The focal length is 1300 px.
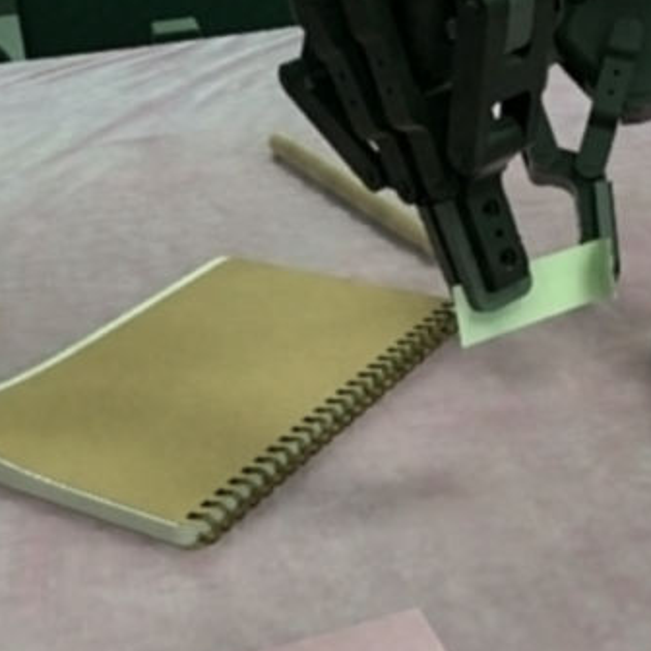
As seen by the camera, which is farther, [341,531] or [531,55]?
[341,531]

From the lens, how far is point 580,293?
424 millimetres

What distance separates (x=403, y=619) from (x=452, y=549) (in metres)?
0.138

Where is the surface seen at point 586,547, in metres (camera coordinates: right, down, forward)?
(0.092, 0.078, 0.459)

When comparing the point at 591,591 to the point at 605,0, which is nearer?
the point at 591,591

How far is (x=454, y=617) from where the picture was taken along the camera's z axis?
43.2 cm

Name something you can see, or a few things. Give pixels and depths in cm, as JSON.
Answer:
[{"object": "bent pale strip", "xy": [582, 281], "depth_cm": 42.4}, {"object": "wooden drumstick", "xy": [400, 221], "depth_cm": 72.1}, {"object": "brown spiral notebook", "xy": [171, 411], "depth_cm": 55.1}]

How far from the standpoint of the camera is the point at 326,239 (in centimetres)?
73.7

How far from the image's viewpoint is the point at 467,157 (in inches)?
14.54

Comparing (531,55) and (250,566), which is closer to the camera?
(531,55)

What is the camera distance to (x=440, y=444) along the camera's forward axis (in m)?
0.529

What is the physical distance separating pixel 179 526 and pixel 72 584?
0.139 feet

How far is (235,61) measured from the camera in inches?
44.08

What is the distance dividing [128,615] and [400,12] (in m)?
0.222

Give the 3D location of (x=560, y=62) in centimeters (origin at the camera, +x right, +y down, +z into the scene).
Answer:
(10.0, -11.2, 55.1)

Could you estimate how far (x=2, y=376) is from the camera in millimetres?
617

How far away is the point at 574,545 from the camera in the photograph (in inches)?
18.15

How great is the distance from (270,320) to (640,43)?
0.701 ft
